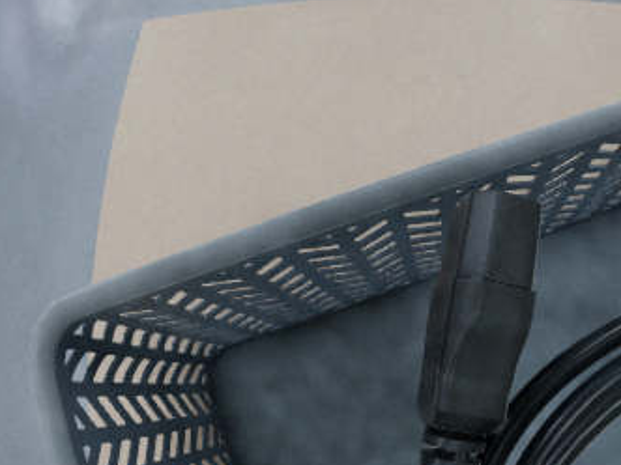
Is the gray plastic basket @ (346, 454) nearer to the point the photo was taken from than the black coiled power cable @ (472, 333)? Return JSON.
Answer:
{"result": false}
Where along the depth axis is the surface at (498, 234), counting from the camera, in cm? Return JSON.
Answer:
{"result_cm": 9.1}
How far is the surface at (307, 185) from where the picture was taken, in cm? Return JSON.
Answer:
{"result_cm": 29.2}
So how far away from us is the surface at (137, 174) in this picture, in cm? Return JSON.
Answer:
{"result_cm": 32.5}
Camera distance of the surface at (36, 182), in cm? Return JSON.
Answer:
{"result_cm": 152.3}
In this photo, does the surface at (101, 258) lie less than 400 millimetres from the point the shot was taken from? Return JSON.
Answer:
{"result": true}
